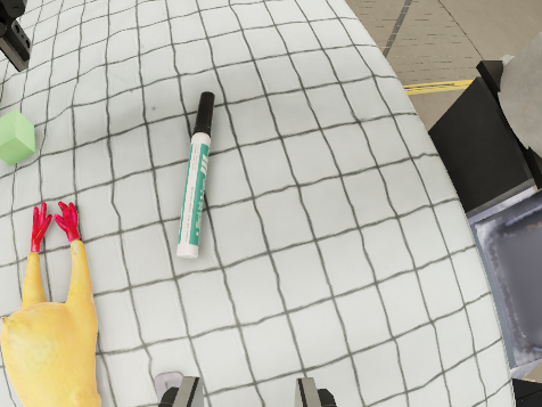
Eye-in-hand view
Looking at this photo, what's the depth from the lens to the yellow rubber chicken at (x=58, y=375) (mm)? About 170 mm.
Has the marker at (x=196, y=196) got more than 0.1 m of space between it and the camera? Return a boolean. true
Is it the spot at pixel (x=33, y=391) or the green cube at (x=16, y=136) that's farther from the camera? It's the green cube at (x=16, y=136).
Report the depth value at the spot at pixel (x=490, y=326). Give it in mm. Roughly 244 mm.
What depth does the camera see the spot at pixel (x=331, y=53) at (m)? The depth is 0.324 m.
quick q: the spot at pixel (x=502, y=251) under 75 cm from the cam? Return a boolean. true
